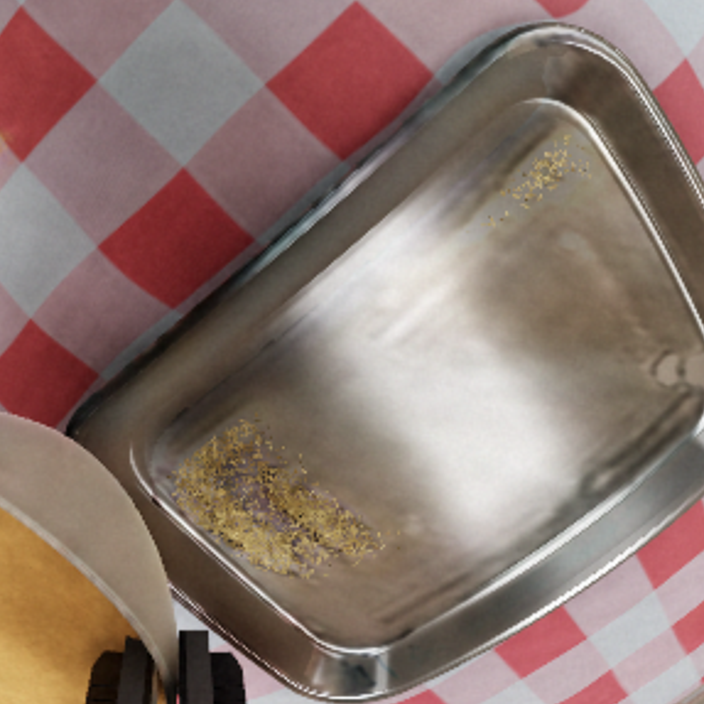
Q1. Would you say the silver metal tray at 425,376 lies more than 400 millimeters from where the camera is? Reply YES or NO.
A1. NO

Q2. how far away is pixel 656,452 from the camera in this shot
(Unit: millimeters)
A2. approximately 227 millimeters

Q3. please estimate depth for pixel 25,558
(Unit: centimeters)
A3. approximately 10.0 centimeters

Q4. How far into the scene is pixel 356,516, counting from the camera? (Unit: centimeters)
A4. approximately 22.4 centimeters

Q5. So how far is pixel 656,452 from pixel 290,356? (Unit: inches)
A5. approximately 6.4 inches

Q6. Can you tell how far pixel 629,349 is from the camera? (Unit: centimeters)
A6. approximately 20.9 centimeters

